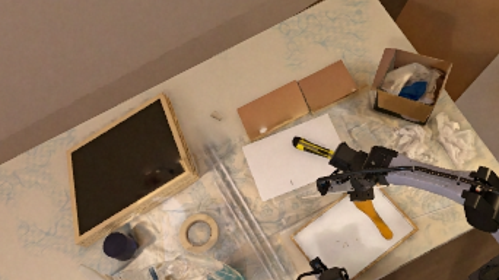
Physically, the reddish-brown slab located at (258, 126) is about 21 cm in length.
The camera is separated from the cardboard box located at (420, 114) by 136 cm.
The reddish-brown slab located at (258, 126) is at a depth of 149 cm.
